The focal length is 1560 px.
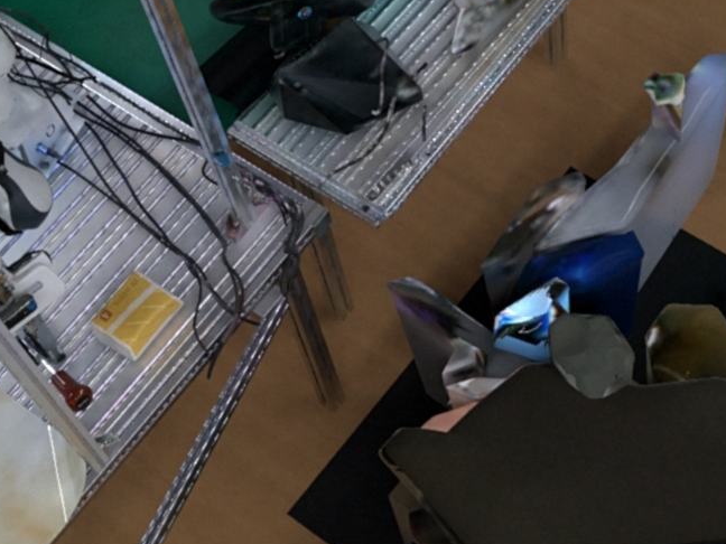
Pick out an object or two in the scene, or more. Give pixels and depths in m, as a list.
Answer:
- steering wheel (314, 31): 2.669 m
- yellow tissue pack (138, 318): 2.502 m

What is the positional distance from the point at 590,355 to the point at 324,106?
0.62 m

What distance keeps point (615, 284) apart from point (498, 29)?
0.55 metres

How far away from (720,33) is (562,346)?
124.1 cm

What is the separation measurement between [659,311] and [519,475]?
0.83m

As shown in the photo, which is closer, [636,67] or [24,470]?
[24,470]

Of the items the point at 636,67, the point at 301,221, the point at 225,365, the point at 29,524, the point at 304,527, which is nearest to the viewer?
the point at 29,524

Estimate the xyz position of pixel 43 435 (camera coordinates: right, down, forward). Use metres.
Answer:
(-0.511, 0.262, 2.483)

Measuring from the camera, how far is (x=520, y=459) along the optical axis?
2.58 m

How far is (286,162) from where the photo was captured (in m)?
2.73

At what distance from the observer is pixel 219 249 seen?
2610 millimetres

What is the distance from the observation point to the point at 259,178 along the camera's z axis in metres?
2.65

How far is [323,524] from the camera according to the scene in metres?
3.13

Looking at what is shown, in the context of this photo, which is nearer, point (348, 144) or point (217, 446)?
point (348, 144)

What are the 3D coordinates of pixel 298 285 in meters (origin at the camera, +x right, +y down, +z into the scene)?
(-0.116, 0.025, 2.800)

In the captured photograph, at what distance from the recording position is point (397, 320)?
333.5 centimetres

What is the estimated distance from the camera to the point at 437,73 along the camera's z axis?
2776mm

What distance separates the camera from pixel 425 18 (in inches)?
111.74
